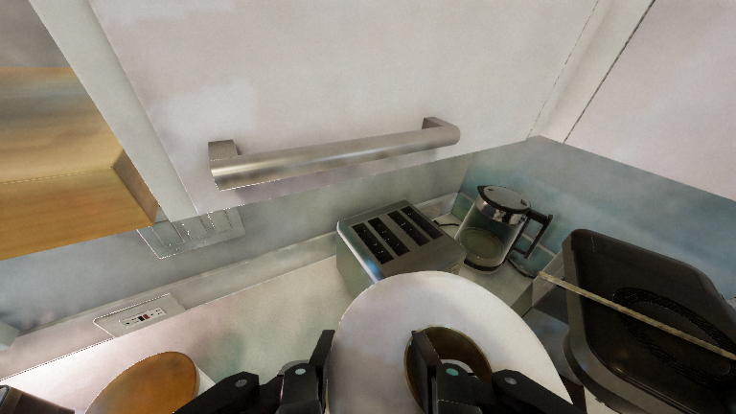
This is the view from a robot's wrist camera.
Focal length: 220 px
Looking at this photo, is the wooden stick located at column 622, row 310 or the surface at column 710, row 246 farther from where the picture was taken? The surface at column 710, row 246.
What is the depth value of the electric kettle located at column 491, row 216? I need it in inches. 24.5 inches.
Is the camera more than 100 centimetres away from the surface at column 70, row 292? No.
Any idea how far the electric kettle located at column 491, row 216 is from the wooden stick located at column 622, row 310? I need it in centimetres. 36.8 centimetres.
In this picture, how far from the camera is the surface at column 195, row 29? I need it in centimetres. 9.7 centimetres.
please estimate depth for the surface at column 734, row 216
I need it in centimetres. 40.5 centimetres.
